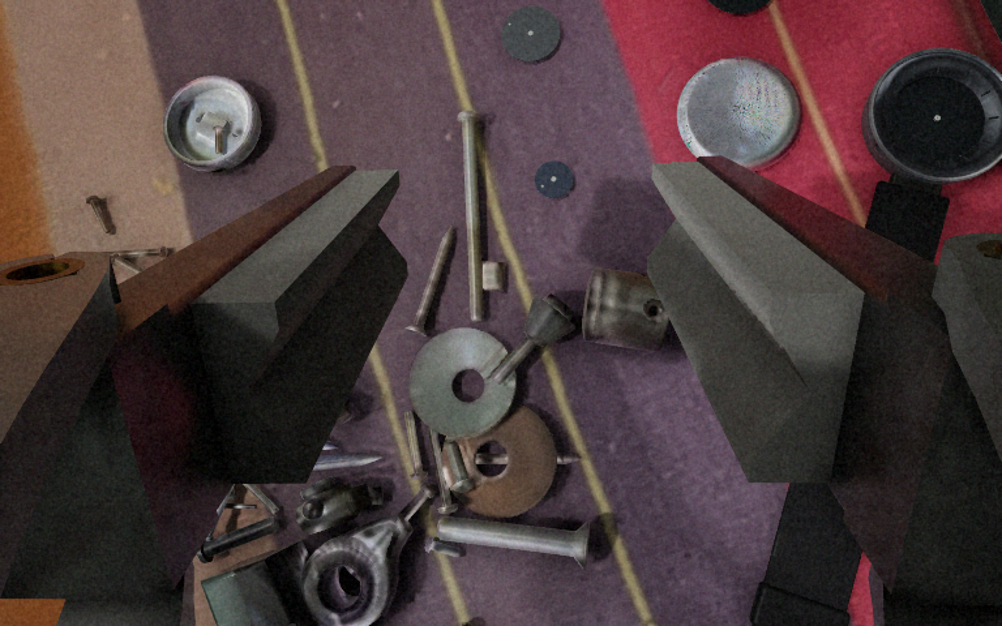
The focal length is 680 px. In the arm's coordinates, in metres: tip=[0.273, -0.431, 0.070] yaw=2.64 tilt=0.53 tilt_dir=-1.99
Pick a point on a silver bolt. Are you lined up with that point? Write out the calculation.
Silver bolt: at (576, 539)
Going straight down, the gripper lands at: (540, 282)
Gap right in the picture ~ 0.008 m
Gap up in the picture ~ -0.065 m
Picture right, in the arm's axes = (cos(yaw), sin(yaw)) = (cos(2.64), sin(2.64)) = (-0.877, 0.481)
Picture up, in the arm's axes = (-sin(yaw), cos(yaw)) = (-0.481, -0.877)
Move = gap right * picture right + gap up * picture up = 0.008 * (-0.877, 0.481) + (-0.065) * (-0.481, -0.877) = (0.024, 0.061) m
New position = tip + move = (0.273, -0.431) + (0.024, 0.061) = (0.297, -0.370) m
Distance to move = sqrt(0.024**2 + 0.061**2) = 0.066 m
Lined up (within 0.02 m)? 0.066 >= 0.02, so no
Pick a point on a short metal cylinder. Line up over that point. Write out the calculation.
Short metal cylinder: at (626, 294)
Going straight down, the gripper lands at: (540, 282)
Gap right in the picture ~ 0.021 m
Gap up in the picture ~ -0.007 m
Picture right, in the arm's axes = (cos(yaw), sin(yaw)) = (cos(2.64), sin(2.64)) = (-0.877, 0.481)
Picture up, in the arm's axes = (-sin(yaw), cos(yaw)) = (-0.481, -0.877)
Move = gap right * picture right + gap up * picture up = 0.021 * (-0.877, 0.481) + (-0.007) * (-0.481, -0.877) = (-0.015, 0.016) m
New position = tip + move = (0.273, -0.431) + (-0.015, 0.016) = (0.258, -0.415) m
Distance to move = sqrt((-0.015)**2 + 0.016**2) = 0.022 m
Already lined up (within 0.02 m)? 0.022 >= 0.02, so no
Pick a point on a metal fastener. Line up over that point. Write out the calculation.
Metal fastener: at (423, 311)
Going straight down, the gripper lands at: (540, 282)
Gap right in the picture ~ -0.031 m
Gap up in the picture ~ -0.008 m
Picture right, in the arm's axes = (cos(yaw), sin(yaw)) = (cos(2.64), sin(2.64)) = (-0.877, 0.481)
Picture up, in the arm's axes = (-sin(yaw), cos(yaw)) = (-0.481, -0.877)
Move = gap right * picture right + gap up * picture up = -0.031 * (-0.877, 0.481) + (-0.008) * (-0.481, -0.877) = (0.031, -0.008) m
New position = tip + move = (0.273, -0.431) + (0.031, -0.008) = (0.304, -0.439) m
Distance to move = sqrt(0.031**2 + (-0.008)**2) = 0.032 m
Already lined up (within 0.02 m)? 0.032 >= 0.02, so no
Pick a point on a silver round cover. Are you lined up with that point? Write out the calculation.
Silver round cover: at (746, 131)
Going straight down, the gripper lands at: (540, 282)
Gap right in the picture ~ 0.055 m
Gap up in the picture ~ 0.038 m
Picture right, in the arm's axes = (cos(yaw), sin(yaw)) = (cos(2.64), sin(2.64)) = (-0.877, 0.481)
Picture up, in the arm's axes = (-sin(yaw), cos(yaw)) = (-0.481, -0.877)
Move = gap right * picture right + gap up * picture up = 0.055 * (-0.877, 0.481) + 0.038 * (-0.481, -0.877) = (-0.067, -0.007) m
New position = tip + move = (0.273, -0.431) + (-0.067, -0.007) = (0.206, -0.438) m
Distance to move = sqrt((-0.067)**2 + (-0.007)**2) = 0.067 m
Lined up (within 0.02 m)? 0.067 >= 0.02, so no
